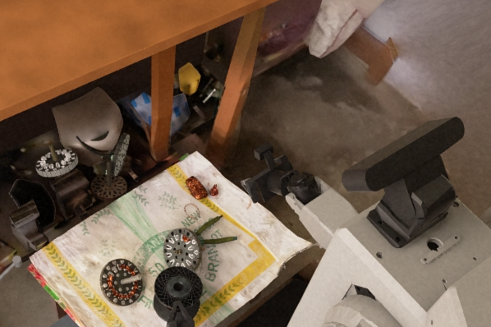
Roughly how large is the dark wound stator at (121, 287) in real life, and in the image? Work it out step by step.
Real size ≈ 12.4 cm
Edges: (116, 258), (125, 306)
Size in the image = √((125 − 116)² + (306 − 258)²) = 49 px
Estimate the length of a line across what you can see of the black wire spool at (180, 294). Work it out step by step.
Real size ≈ 11.6 cm
Edges: (155, 294), (201, 294)
Size in the image = 201 − 155 = 46 px
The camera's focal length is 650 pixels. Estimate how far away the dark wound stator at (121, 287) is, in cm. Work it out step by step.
Depth = focal length × real size / size in the image = 650 × 12.4 / 49 = 164.5 cm
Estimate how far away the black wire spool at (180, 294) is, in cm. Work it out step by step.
Depth = focal length × real size / size in the image = 650 × 11.6 / 46 = 163.9 cm
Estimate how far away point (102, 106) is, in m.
2.009
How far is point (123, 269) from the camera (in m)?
1.689
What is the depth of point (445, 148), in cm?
82.1
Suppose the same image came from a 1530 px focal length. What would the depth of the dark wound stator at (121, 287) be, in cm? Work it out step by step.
Depth = focal length × real size / size in the image = 1530 × 12.4 / 49 = 387.2 cm
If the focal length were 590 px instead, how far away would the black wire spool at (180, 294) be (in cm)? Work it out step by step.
Depth = focal length × real size / size in the image = 590 × 11.6 / 46 = 148.8 cm
